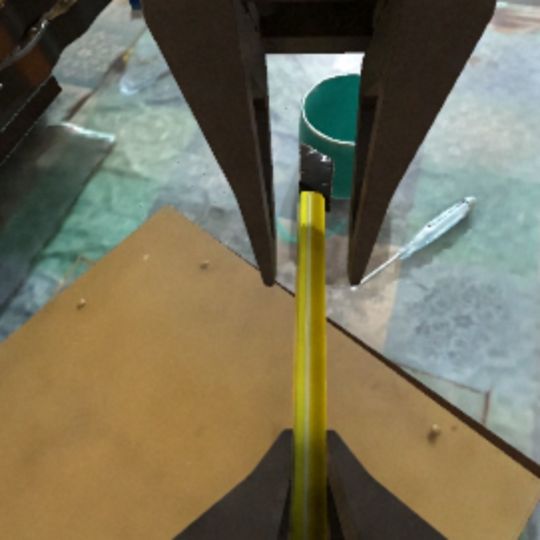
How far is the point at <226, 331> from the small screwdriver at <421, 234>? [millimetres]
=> 154 millimetres
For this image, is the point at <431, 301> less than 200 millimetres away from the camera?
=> No
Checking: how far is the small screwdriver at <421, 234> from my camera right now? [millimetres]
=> 256 millimetres
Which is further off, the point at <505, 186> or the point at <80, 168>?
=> The point at <80, 168>
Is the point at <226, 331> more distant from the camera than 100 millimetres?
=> Yes
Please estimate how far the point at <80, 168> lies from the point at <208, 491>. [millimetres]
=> 286 millimetres
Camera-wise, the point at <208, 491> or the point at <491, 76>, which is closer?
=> The point at <208, 491>
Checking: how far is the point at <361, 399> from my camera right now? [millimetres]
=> 181 millimetres
